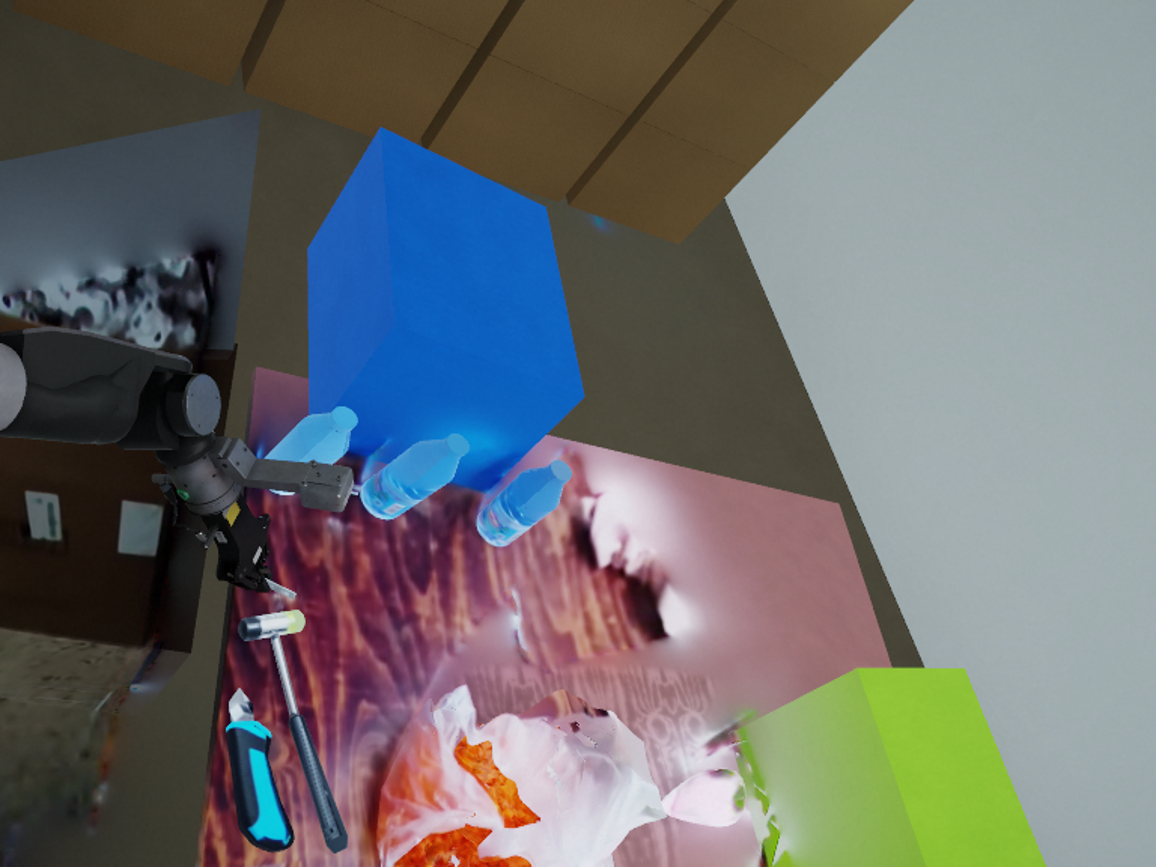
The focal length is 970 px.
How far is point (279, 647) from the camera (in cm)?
106.9
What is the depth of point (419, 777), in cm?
104.5
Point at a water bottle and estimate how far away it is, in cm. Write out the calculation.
Position in the image: (404, 489)
Opposite edges: (394, 459), (424, 498)
Size in the image = sqrt((424 - 394)^2 + (498 - 459)^2) = 49 px
True size ≈ 6.0 cm
Distance from the camera = focal length * true size / size in the image = 970 * 6.0 / 49 = 118.8 cm
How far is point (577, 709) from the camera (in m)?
1.180
